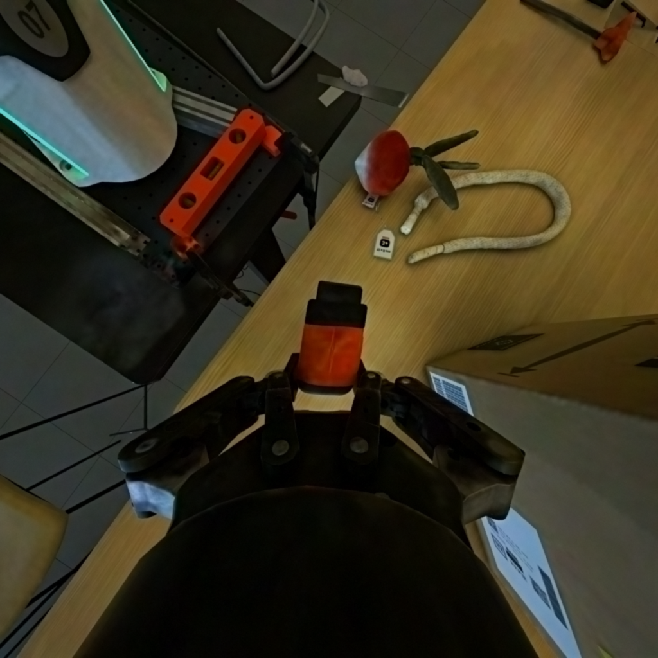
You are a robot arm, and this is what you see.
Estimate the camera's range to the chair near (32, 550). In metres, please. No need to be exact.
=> 0.51
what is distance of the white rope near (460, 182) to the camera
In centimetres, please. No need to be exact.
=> 33
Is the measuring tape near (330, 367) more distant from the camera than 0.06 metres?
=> Yes.
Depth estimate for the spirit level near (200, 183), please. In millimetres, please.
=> 262
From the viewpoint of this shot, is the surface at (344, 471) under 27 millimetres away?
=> No.
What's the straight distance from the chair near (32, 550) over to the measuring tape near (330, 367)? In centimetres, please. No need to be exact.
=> 102
